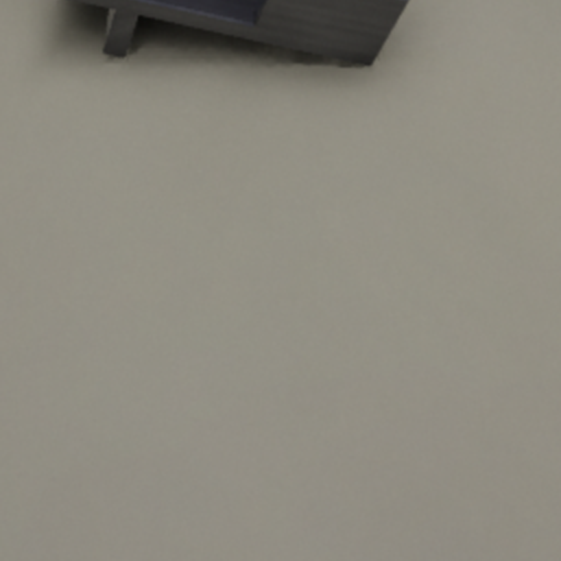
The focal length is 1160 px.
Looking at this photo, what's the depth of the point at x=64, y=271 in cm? Its depth is about 12.6 cm.
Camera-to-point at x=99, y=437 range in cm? Estimated at 11.7 cm.
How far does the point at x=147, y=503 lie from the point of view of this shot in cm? Looks like 11.4 cm.
